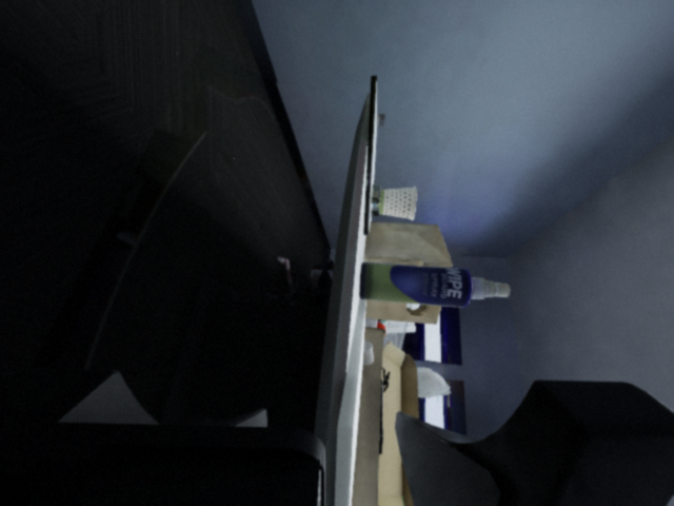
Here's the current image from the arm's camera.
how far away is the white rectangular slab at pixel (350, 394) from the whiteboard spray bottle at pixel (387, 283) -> 6.7 inches
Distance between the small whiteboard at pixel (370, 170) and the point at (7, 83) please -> 32.0 inches
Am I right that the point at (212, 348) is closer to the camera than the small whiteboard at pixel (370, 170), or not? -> no
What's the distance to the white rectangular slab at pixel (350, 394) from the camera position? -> 7.4 inches
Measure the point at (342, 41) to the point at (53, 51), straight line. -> 52.3 inches
